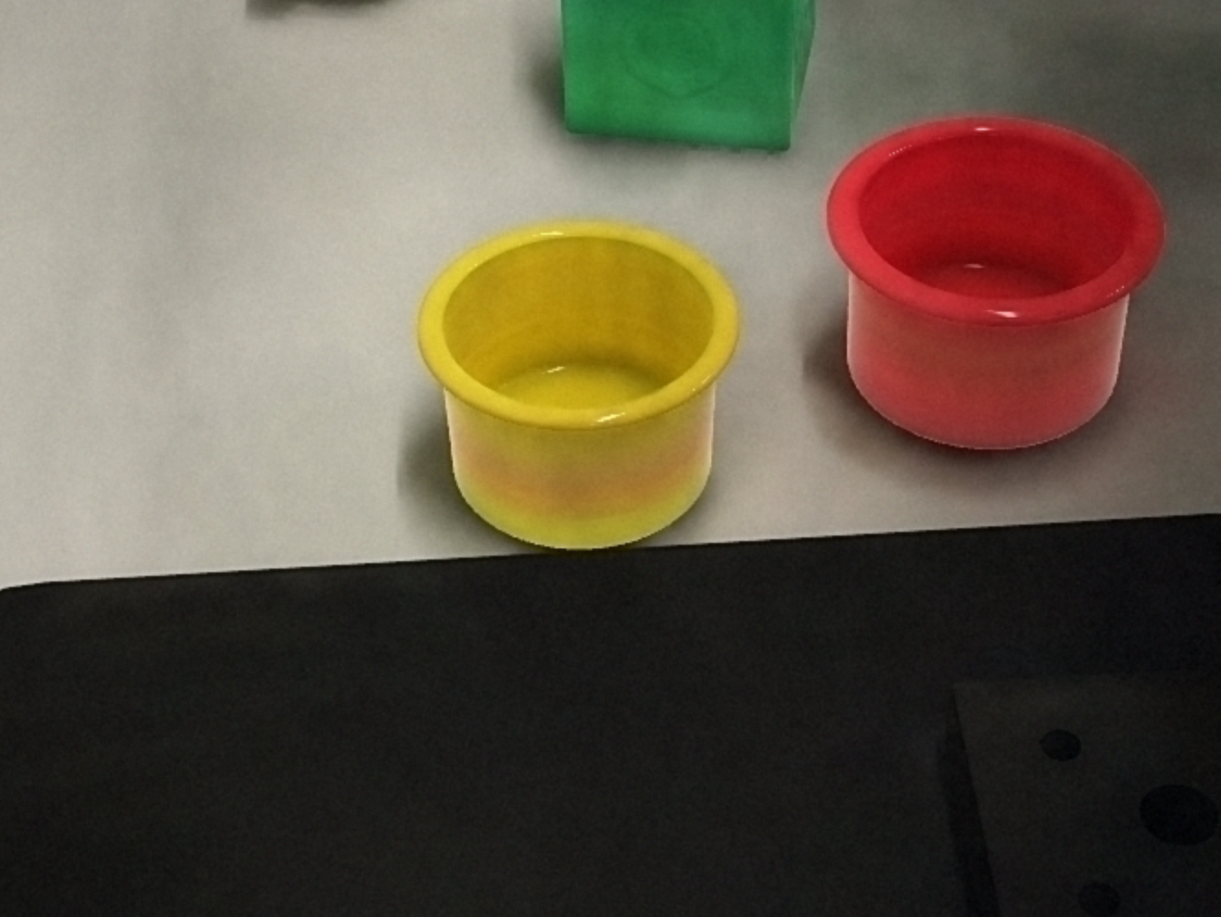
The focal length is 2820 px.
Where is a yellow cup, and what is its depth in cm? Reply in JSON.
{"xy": [624, 444], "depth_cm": 54.8}
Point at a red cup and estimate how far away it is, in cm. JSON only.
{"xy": [1025, 272], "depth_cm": 62.0}
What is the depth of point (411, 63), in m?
0.703
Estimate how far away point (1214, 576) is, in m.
0.407
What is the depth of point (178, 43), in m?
0.714
